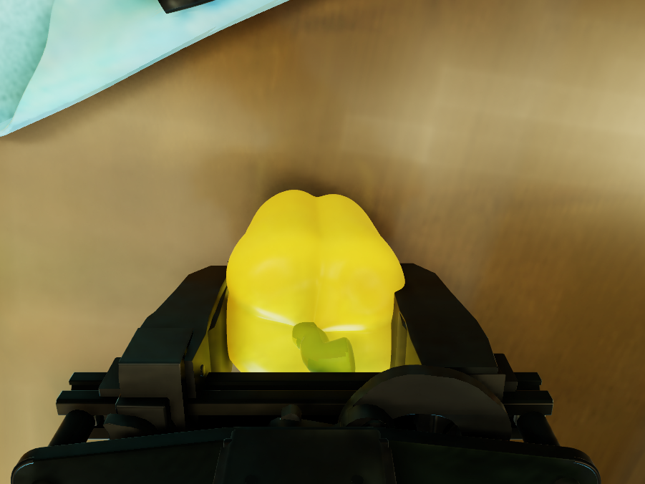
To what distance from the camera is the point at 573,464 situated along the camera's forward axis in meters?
0.099

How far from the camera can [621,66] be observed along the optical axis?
6.59 inches

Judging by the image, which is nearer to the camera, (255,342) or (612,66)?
(255,342)

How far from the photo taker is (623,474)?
23.0 cm

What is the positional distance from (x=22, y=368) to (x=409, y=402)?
15.6 centimetres

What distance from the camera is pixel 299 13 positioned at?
160 millimetres

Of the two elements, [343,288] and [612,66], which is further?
[612,66]

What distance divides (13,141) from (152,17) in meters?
0.058

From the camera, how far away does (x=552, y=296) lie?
0.646ft

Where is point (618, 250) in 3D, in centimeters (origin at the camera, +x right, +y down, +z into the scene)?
(9.5, 0.3, 19.0)

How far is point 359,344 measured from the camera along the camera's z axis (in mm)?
140

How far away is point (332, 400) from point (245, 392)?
0.057 ft

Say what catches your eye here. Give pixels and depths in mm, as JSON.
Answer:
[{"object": "yellow bell pepper", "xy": [290, 276], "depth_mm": 133}]

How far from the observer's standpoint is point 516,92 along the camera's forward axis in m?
0.170

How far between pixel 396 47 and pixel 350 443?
11.1 centimetres

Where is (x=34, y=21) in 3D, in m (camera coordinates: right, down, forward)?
(-0.076, -0.058, 0.157)

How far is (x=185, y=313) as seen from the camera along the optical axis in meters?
0.129

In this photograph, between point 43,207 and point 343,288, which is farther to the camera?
point 43,207
